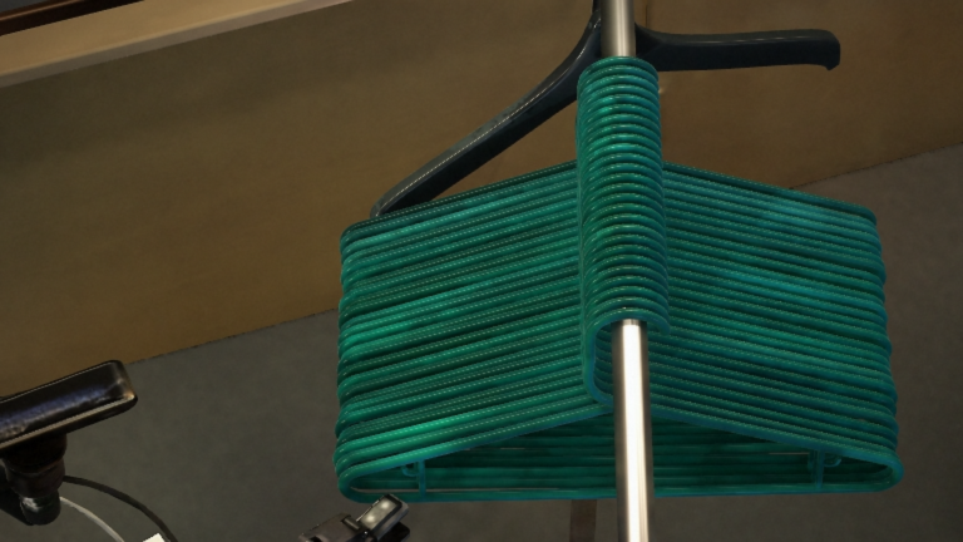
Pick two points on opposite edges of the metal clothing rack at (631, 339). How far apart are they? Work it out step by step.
Actual span ≈ 2.6 cm
Opposite edges: (614, 431), (651, 430)
Apparent span = √((651 − 614)² + (431 − 430)²) = 37 px
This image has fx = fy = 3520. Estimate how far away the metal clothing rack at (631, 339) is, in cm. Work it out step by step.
Depth = focal length × actual span ÷ apparent span = 3520 × 2.6 ÷ 37 = 247.4 cm
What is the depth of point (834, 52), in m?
2.89
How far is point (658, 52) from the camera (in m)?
2.78
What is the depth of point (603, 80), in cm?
259.0
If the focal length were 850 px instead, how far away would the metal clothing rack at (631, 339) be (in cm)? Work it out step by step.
Depth = focal length × actual span ÷ apparent span = 850 × 2.6 ÷ 37 = 59.7 cm
